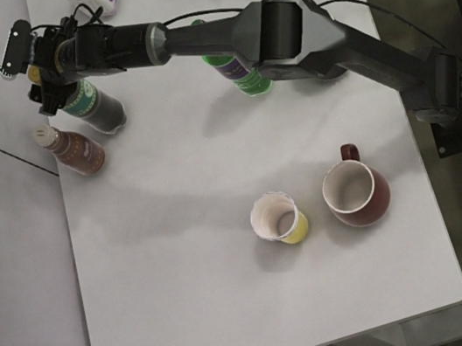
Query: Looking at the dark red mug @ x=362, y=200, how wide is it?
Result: about 0.11 m
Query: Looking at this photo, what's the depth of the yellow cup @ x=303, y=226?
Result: about 1.73 m
